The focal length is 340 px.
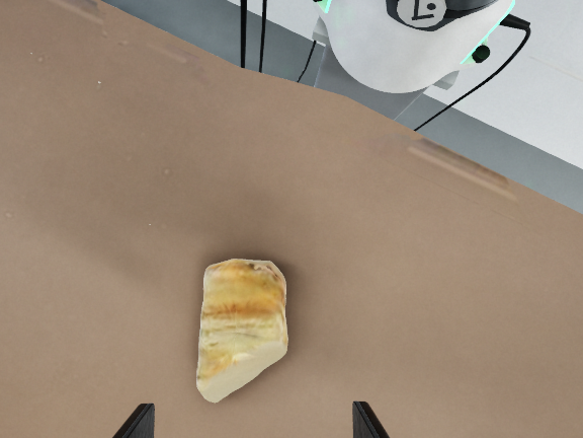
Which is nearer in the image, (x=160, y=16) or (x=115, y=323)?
(x=115, y=323)

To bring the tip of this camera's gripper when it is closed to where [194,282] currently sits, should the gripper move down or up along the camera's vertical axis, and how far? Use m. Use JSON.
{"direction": "up", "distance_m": 0.044}

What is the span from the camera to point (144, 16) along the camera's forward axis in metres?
1.01

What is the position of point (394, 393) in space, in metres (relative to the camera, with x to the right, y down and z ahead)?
(0.070, 0.120, 0.240)

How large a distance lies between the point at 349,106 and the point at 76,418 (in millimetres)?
290

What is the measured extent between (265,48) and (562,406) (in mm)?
1049

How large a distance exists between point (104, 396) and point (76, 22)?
270mm

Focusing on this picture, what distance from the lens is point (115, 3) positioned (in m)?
1.01

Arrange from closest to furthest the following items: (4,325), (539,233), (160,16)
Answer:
(4,325)
(539,233)
(160,16)

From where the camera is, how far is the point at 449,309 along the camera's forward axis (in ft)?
0.81

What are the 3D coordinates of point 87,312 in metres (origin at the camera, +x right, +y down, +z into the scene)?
(-0.143, 0.065, 0.229)

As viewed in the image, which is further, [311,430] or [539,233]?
[539,233]

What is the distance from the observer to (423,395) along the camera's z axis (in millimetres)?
241

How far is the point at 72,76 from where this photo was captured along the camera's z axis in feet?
0.79

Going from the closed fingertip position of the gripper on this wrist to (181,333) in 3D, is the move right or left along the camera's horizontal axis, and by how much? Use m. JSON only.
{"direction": "left", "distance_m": 0.059}

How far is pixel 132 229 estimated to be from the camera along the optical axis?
0.771 feet

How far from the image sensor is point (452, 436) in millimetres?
240

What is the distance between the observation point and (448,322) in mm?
246

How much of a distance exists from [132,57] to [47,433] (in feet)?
0.89

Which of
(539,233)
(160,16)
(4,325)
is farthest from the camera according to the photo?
(160,16)

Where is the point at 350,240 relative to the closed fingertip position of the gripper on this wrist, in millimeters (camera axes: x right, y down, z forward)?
(59, -73, 88)

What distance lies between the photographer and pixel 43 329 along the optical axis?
22.6 cm

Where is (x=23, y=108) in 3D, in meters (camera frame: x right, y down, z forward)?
(-0.196, -0.080, 0.236)

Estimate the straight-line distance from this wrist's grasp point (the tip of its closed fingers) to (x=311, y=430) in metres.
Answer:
0.10

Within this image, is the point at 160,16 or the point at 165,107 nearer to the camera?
the point at 165,107

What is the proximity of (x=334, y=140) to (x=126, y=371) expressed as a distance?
21.8 centimetres

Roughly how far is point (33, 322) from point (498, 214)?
0.34m
